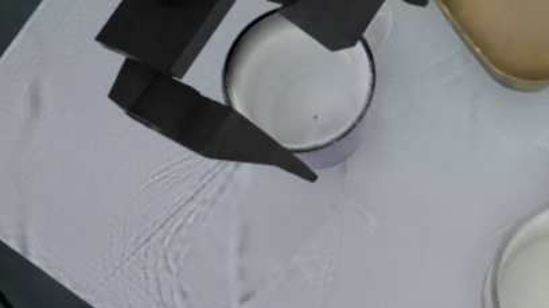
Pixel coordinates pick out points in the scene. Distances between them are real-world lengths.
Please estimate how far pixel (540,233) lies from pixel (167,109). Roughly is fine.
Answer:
10in
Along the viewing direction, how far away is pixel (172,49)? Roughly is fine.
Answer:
14in
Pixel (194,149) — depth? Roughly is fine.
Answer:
15in
